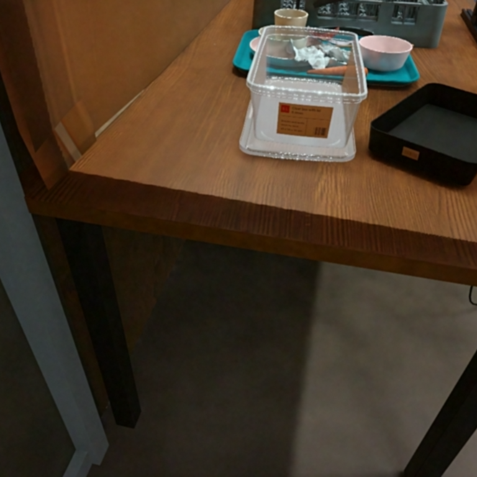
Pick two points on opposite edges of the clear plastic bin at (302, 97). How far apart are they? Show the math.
Actual span: about 18.4 cm
Edges: (246, 81), (367, 92)
Apparent span = sqrt((367 - 246)^2 + (92 - 81)^2) = 121 px
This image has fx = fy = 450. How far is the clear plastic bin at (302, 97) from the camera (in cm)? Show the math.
Depth = focal length * actual span / apparent span = 450 * 18.4 / 121 = 68.4 cm
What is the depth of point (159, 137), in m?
0.783
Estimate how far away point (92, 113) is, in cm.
76.6
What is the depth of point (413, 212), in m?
0.639
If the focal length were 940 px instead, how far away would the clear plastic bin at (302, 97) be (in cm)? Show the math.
Depth = focal length * actual span / apparent span = 940 * 18.4 / 121 = 142.9 cm
